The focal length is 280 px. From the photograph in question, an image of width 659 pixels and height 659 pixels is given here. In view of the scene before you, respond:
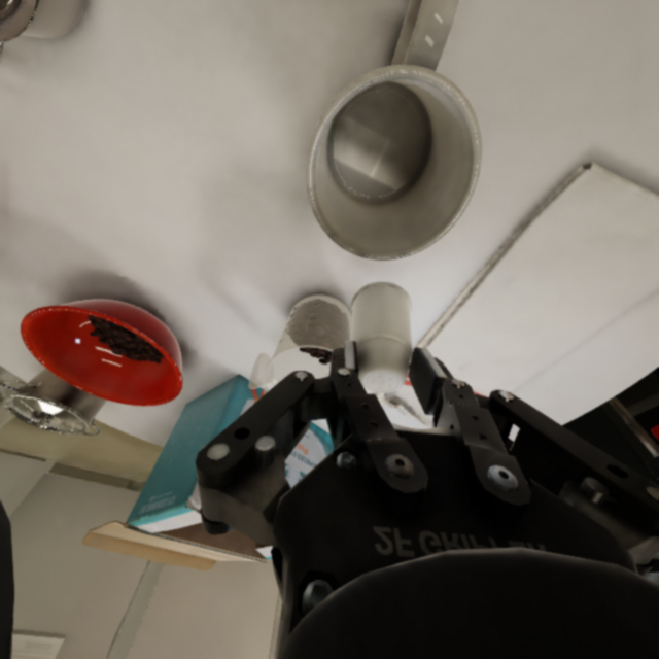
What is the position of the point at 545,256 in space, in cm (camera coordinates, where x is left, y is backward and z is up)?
(-18.6, -24.1, 6.3)

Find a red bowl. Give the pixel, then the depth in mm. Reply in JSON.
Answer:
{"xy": [109, 380], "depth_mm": 363}

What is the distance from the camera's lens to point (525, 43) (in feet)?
0.545

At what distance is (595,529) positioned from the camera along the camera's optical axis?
0.068 meters

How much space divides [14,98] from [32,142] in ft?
0.091

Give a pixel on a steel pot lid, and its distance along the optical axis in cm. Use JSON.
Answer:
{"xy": [62, 416], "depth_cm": 36.9}

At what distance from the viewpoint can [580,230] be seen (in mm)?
224

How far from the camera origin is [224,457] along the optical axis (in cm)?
7.6

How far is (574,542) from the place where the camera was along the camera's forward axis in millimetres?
65

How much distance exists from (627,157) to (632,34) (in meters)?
0.071

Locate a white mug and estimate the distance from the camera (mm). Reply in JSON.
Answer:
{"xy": [382, 147], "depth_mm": 200}

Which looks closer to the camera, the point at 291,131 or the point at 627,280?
the point at 291,131

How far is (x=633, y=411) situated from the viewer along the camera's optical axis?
4.397 ft

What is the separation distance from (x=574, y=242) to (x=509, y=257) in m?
0.048

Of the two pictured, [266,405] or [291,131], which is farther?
[291,131]

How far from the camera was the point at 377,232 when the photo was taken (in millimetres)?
181

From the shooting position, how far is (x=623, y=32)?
0.526 feet

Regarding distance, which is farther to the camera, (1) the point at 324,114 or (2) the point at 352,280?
(2) the point at 352,280

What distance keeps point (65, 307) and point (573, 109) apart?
42.8 centimetres

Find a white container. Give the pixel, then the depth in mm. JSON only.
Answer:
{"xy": [378, 312], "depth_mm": 176}

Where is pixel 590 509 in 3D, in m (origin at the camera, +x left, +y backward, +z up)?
(-0.074, -0.079, -0.051)
